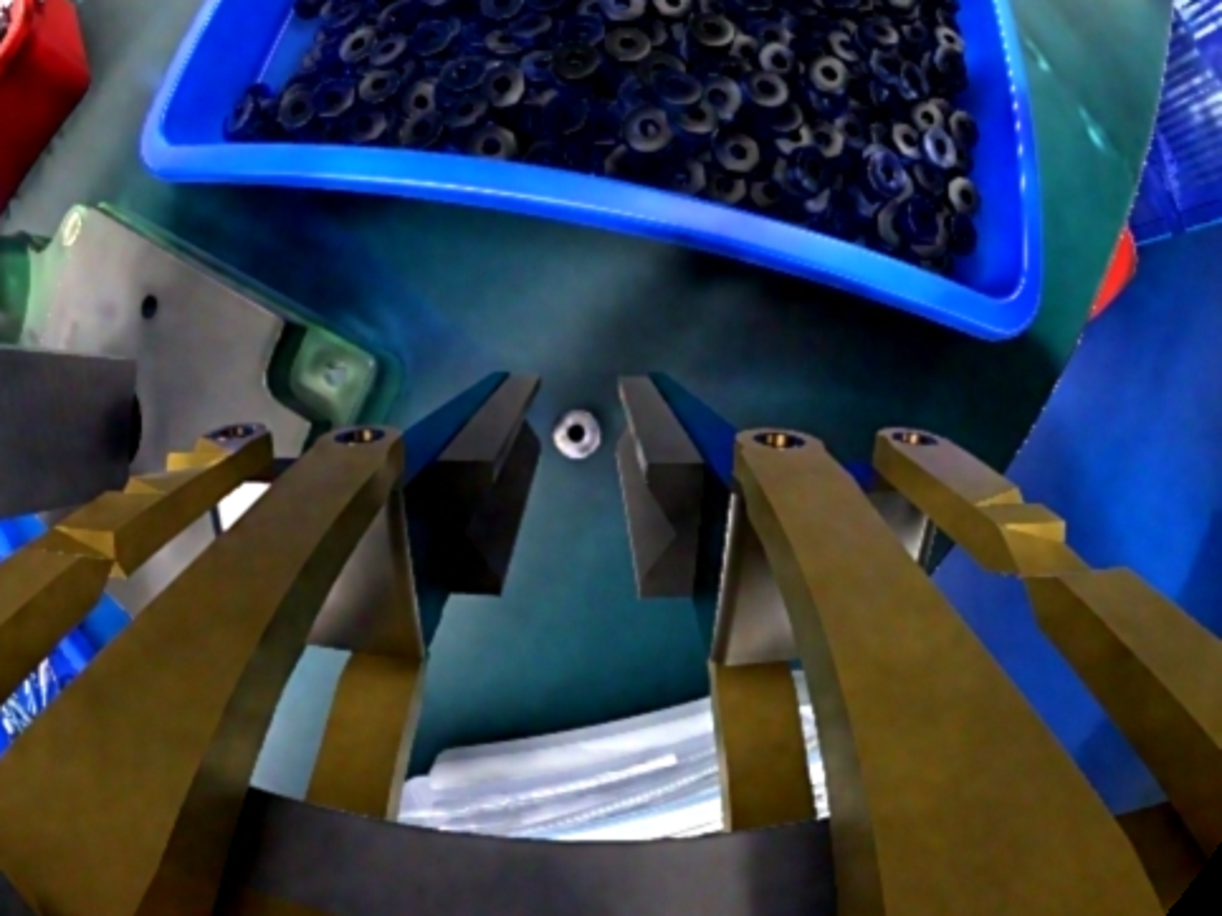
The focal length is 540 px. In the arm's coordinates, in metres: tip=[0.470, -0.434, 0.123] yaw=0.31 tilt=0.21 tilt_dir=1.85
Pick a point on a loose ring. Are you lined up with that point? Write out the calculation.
Loose ring: pixel (585, 423)
Where the gripper would land: (579, 414)
Offset right in the image ≈ 0.002 m
Offset up in the image ≈ -0.003 m
Image right, in the arm's axes = (cos(yaw), sin(yaw)) = (cos(0.31), sin(0.31)) = (0.952, 0.305)
Image up, in the arm's axes = (-sin(yaw), cos(yaw)) = (-0.305, 0.952)
Move = offset right · image right + offset up · image up = 0.002 · (0.952, 0.305) + (-0.003) · (-0.305, 0.952) = (0.003, -0.002) m
Goal = tip + move = (0.470, -0.434) + (0.003, -0.002) = (0.473, -0.436) m
Length of the move = √(0.003² + (-0.002)²) = 0.004 m
Lined up (within 0.02 m)? 0.004 < 0.02, so yes
